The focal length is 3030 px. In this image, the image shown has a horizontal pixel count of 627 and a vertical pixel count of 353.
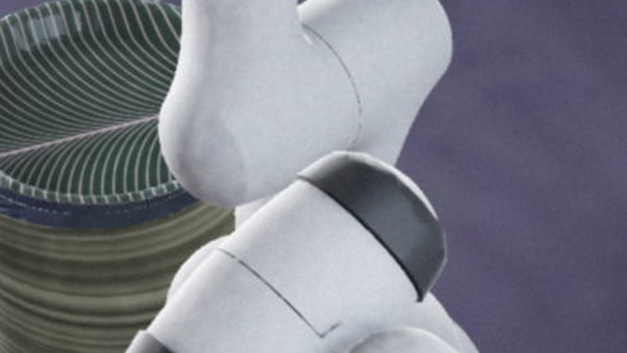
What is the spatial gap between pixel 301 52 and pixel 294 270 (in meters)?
0.482

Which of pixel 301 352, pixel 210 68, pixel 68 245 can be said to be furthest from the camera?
pixel 68 245

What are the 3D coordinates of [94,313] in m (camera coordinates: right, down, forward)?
(-0.195, 0.122, 2.689)

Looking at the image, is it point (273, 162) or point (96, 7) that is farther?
point (96, 7)

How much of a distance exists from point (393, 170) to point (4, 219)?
0.919 meters

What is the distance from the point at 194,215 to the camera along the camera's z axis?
2650 mm

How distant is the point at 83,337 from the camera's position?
2.712 metres

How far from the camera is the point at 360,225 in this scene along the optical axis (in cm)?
173.8

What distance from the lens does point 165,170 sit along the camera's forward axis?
8.771 feet

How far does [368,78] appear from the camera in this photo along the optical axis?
2.220m

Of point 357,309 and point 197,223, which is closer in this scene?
point 357,309

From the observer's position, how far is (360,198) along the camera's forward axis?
1.742 m

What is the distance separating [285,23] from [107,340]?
618mm

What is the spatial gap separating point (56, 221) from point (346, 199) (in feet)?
2.969

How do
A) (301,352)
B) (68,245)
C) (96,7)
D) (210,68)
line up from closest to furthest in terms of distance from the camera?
(301,352) → (210,68) → (68,245) → (96,7)

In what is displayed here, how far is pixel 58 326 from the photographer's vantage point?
2711mm

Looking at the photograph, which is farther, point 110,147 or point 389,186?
point 110,147

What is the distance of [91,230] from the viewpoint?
2.622 metres

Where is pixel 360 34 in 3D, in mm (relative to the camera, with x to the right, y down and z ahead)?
(34, -104, 2225)

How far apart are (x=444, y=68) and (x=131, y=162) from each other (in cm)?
47.3

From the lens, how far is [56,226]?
2.616 m

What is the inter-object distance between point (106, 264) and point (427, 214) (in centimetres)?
92.7

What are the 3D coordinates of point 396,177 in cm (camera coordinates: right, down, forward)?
(4.8, 0.0, 175.8)
